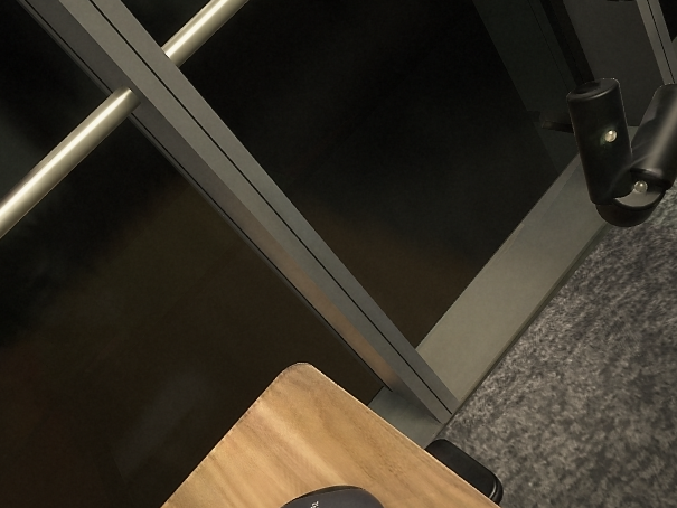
Operator: distance from camera to the point at <389, 337>? Reply in plain English.
Robot: 1.22 m from the camera.
Operator: Camera distance of the point at <323, 429>? Reply in plain English.
Robot: 0.48 m from the camera.
Operator: Give me the direct distance from the point at <389, 337> to the point at <403, 370>. Reply in plain English.
Robot: Around 0.09 m, point to point.
